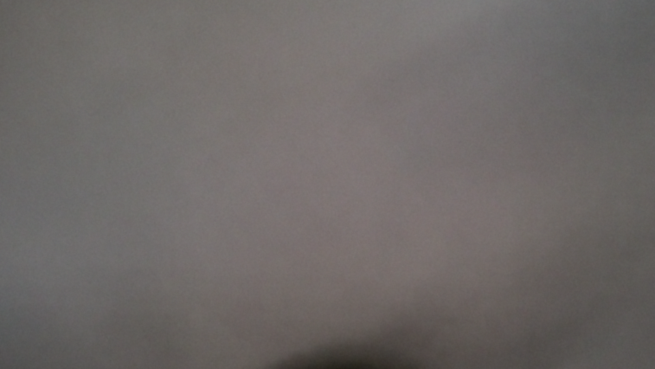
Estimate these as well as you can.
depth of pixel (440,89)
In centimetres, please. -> The depth is 13.7 centimetres.
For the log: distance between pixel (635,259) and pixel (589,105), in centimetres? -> I get 3.5 centimetres.
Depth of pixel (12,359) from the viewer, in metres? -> It's about 0.149 metres away.
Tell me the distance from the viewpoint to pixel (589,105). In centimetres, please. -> About 13.3 centimetres from the camera.
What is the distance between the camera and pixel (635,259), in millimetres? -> Its depth is about 134 millimetres.
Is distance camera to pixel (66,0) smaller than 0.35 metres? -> Yes.
